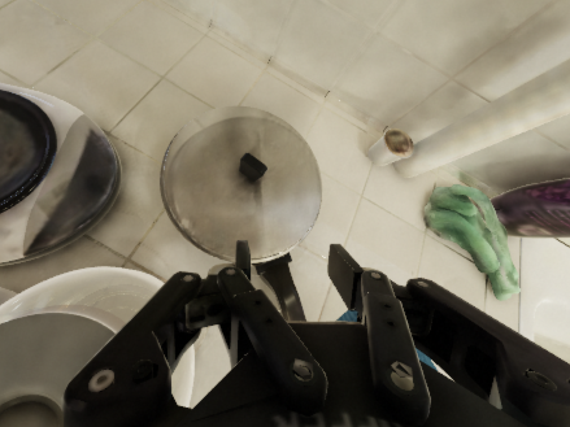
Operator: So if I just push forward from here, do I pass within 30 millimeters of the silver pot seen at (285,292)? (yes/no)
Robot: no
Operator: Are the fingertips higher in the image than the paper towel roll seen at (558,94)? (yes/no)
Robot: No.
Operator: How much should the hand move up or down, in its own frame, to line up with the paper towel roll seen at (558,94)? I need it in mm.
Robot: The gripper's vertical error to the paper towel roll seen at (558,94), expressed in its own frame, is 115 millimeters up.
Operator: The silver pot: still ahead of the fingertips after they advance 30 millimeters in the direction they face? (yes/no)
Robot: yes
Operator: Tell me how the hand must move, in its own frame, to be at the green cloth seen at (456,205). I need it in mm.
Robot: Using the gripper's own axes, the move from the fingertips to the green cloth seen at (456,205) is 278 millimeters to the right, 21 millimeters down and 189 millimeters forward.
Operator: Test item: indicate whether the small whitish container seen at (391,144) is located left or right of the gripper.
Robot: Right for the small whitish container.
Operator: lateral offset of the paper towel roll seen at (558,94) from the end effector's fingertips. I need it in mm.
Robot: About 250 millimeters to the right.
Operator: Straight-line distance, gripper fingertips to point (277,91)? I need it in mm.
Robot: approx 299 millimeters
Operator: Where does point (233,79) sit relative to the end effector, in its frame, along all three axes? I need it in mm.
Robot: Estimate: 49 millimeters to the left, 167 millimeters up and 250 millimeters forward.
